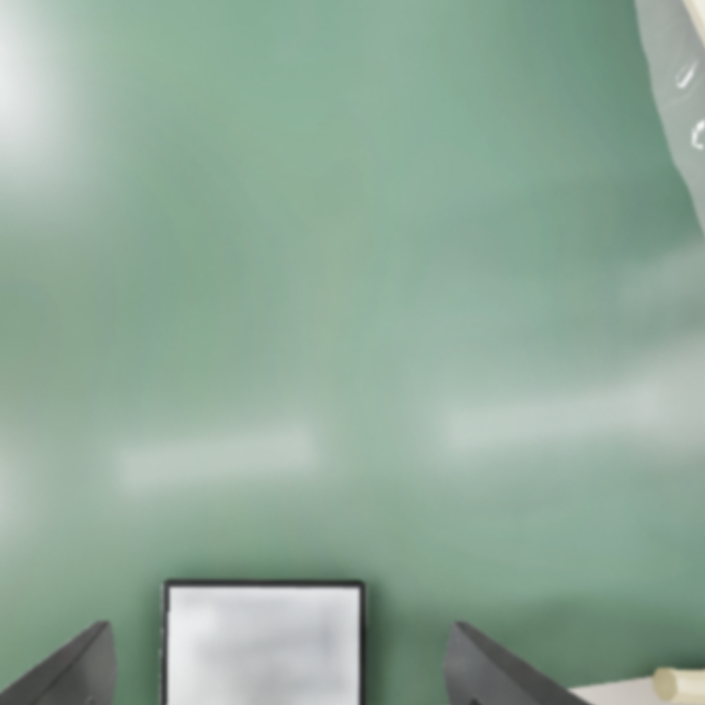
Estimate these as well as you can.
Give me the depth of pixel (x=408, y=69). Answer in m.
0.176 m

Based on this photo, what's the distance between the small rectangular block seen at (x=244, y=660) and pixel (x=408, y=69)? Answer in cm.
16.4 cm

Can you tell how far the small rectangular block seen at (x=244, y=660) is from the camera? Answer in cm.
12.0 cm

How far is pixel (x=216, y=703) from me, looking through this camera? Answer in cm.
11.6 cm

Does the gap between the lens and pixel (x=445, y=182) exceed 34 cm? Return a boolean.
false

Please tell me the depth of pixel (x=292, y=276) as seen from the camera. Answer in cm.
15.5 cm

